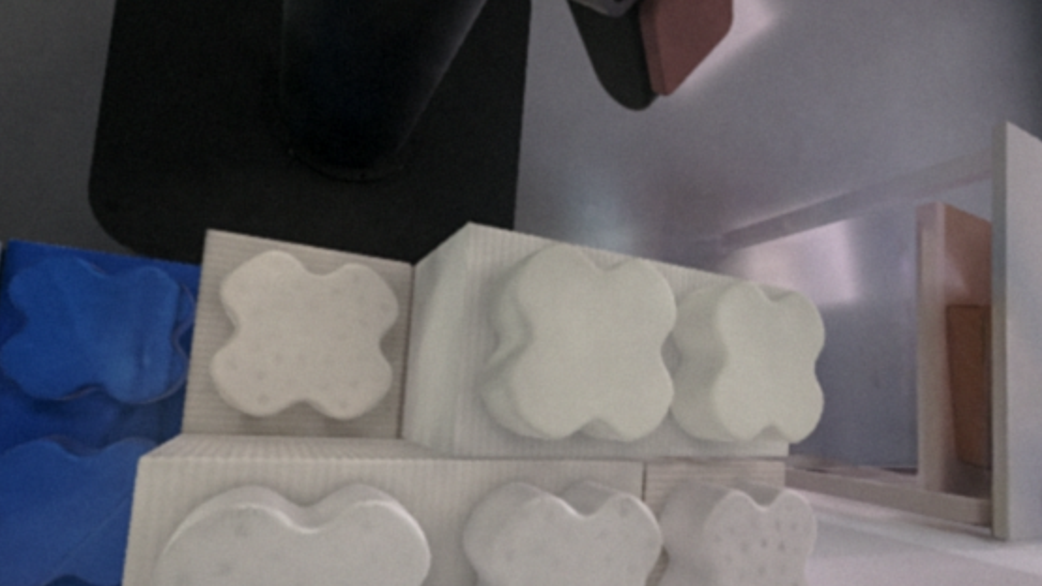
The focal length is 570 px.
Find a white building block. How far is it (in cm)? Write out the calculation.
Pixel: (733, 352)
Edges: (411, 335), (814, 368)
Size in the image = sqrt((814 - 411)^2 + (368 - 335)^2) = 404 px
True size: about 31.7 cm
Depth = focal length * true size / size in the image = 570 * 31.7 / 404 = 44.7 cm
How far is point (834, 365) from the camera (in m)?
1.921
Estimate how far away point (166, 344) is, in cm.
49.2
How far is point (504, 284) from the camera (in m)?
0.344
